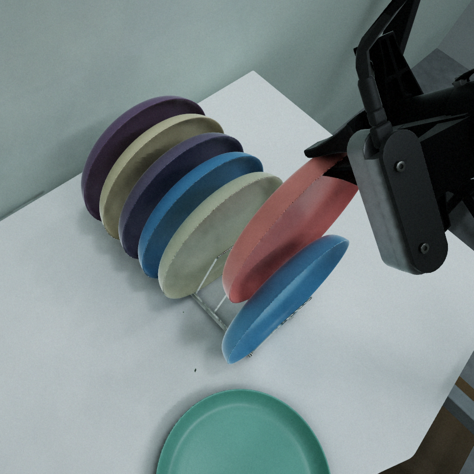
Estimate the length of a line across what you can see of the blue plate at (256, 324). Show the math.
Real span ≈ 17.5 cm
Opposite edges: (222, 350), (343, 237)
Apparent span = sqrt((343 - 222)^2 + (350 - 237)^2) = 166 px
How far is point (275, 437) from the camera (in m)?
0.529
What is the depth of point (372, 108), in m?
0.226
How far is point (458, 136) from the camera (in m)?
0.243
